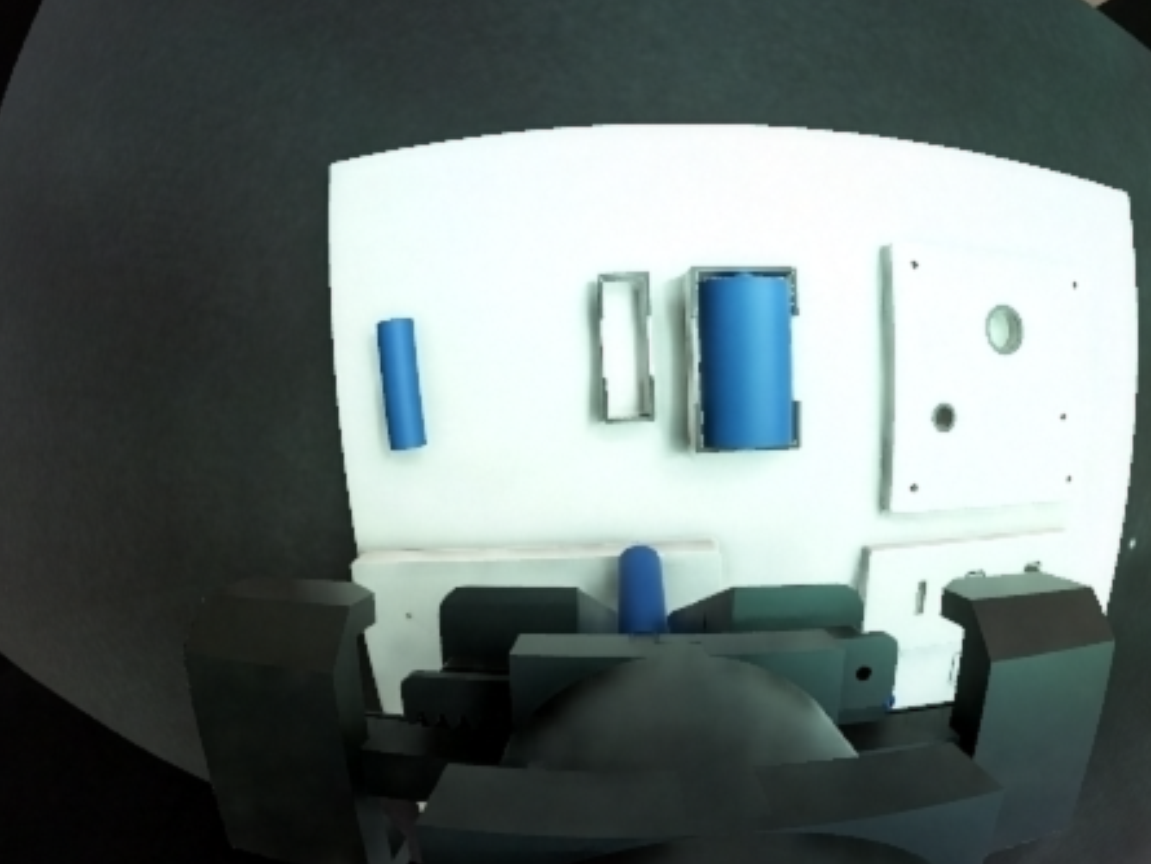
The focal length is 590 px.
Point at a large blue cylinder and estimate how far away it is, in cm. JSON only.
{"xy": [751, 407], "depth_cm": 19.0}
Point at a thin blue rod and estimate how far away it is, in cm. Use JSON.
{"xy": [397, 399], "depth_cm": 20.7}
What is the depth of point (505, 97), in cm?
20.0
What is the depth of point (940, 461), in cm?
21.8
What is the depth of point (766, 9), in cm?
19.0
